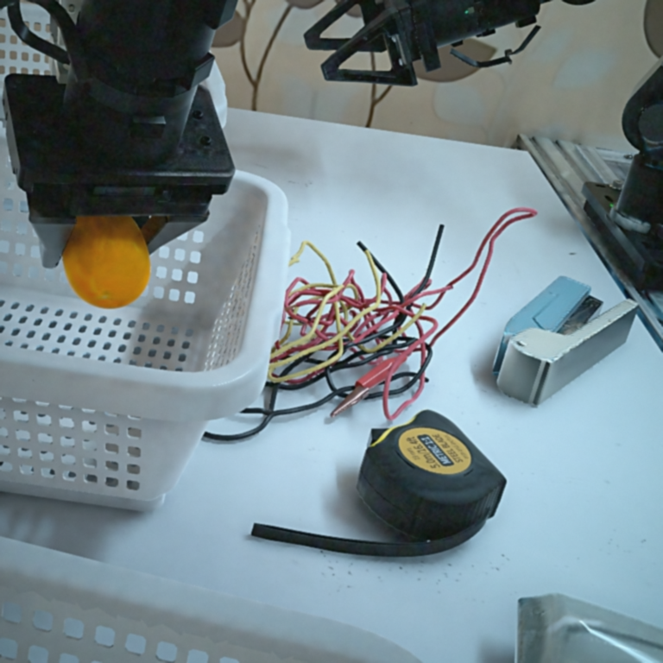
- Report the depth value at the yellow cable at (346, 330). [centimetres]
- 61.1cm
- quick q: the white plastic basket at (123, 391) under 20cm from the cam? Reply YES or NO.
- NO
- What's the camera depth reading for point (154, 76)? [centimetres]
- 41.5cm
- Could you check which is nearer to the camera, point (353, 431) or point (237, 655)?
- point (237, 655)
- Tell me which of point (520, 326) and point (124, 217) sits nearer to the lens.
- point (124, 217)
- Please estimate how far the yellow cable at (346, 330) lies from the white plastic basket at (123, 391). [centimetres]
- 21.9cm
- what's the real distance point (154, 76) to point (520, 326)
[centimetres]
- 35.1cm
